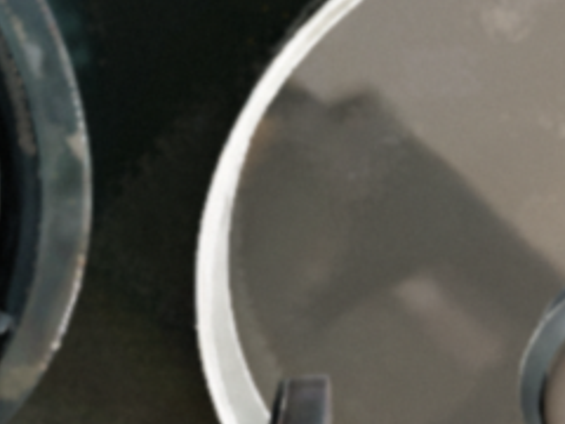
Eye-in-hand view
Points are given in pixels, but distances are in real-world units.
[request] How much is the distance from the spot at pixel (41, 276) to the spot at pixel (156, 411)? Use a full sentence.
[reply] The estimated distance from the spot at pixel (156, 411) to the spot at pixel (41, 276) is 52 mm.
[request] What is the depth value of the spot at pixel (133, 196)? Use a full sentence.
[reply] From the viewpoint of this photo, the spot at pixel (133, 196) is 299 mm away.
[request] How much distance separates the camera from the spot at pixel (43, 279)? Use a full sentence.
[reply] The distance from the camera to the spot at pixel (43, 279) comes out to 303 mm.
[request] What distance separates the spot at pixel (41, 276) from the camera? Use a full sentence.
[reply] Measured from the camera, the spot at pixel (41, 276) is 302 mm away.
[request] How far away from the viewer does the spot at pixel (156, 411) sit? Use a full sentence.
[reply] From the viewpoint of this photo, the spot at pixel (156, 411) is 317 mm away.
[request] how far away is the spot at pixel (38, 314) from the camera in this shot
Use a full sentence.
[reply] Along the camera's viewing axis, the spot at pixel (38, 314) is 306 mm out.
